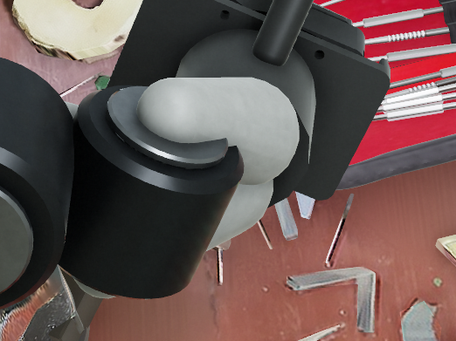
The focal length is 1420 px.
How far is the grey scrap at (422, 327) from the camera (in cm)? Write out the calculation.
True size ≈ 1.9 cm
Edge pixels: (401, 330), (440, 325)
Size in pixels = √((440 - 401)² + (330 - 325)²) = 39 px
Distance = focal length · true size / size in pixels = 1420 · 1.9 / 39 = 69.2 cm
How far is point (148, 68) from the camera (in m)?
0.56
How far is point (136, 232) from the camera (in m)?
0.45
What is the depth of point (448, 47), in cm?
75.5
